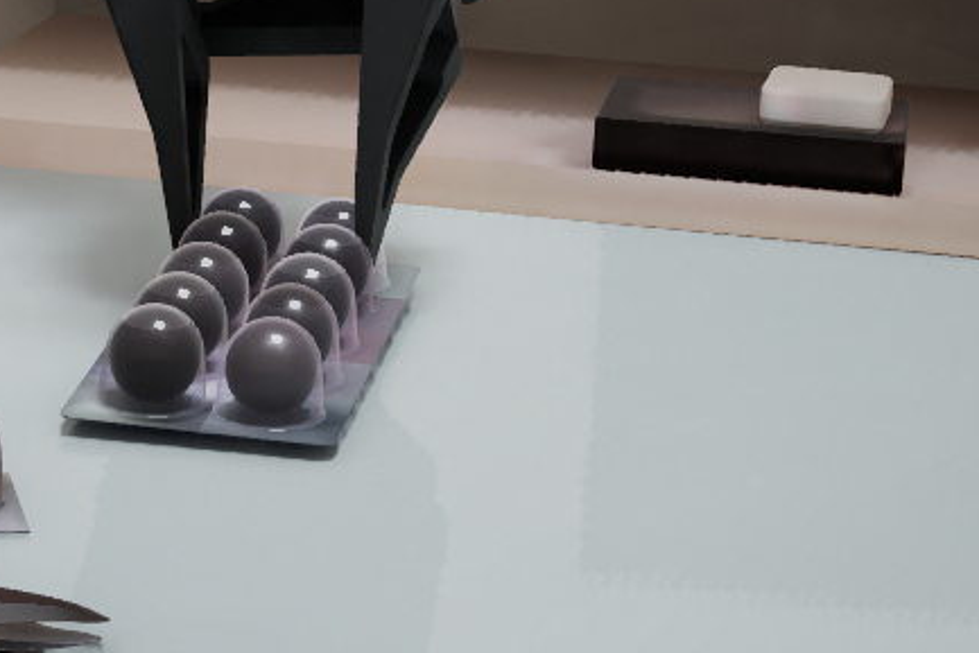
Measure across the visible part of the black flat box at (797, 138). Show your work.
True size ~ 22.3 cm
Edge pixels: (595, 121), (906, 148)
Apparent size = sqrt((906 - 595)**2 + (148 - 121)**2) = 312 px
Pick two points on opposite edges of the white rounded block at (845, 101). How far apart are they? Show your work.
True size ~ 9.2 cm
Edge pixels: (762, 93), (890, 106)
Apparent size = sqrt((890 - 762)**2 + (106 - 93)**2) = 129 px
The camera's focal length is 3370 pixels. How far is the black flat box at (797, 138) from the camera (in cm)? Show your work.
Depth = focal length * true size / apparent size = 3370 * 22.3 / 312 = 240.9 cm
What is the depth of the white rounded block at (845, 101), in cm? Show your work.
Depth = focal length * true size / apparent size = 3370 * 9.2 / 129 = 240.3 cm
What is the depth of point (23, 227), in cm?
97.5
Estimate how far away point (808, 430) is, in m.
0.820
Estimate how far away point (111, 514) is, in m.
0.739
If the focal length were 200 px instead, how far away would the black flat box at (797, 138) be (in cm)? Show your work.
Depth = focal length * true size / apparent size = 200 * 22.3 / 312 = 14.3 cm
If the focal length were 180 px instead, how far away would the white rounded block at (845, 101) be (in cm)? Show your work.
Depth = focal length * true size / apparent size = 180 * 9.2 / 129 = 12.8 cm
